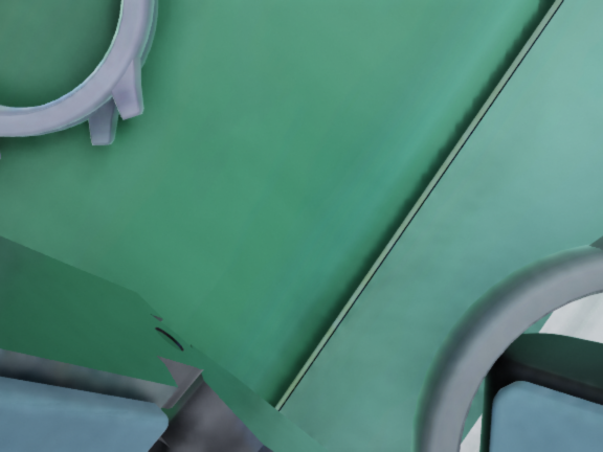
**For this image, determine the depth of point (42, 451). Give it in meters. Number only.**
0.073

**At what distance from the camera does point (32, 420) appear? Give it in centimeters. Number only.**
6.9

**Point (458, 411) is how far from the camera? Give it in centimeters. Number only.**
10.8

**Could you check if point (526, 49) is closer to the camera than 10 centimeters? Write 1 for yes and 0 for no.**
0

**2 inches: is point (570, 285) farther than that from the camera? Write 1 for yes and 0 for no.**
1

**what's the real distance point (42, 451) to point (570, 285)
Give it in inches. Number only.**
2.4

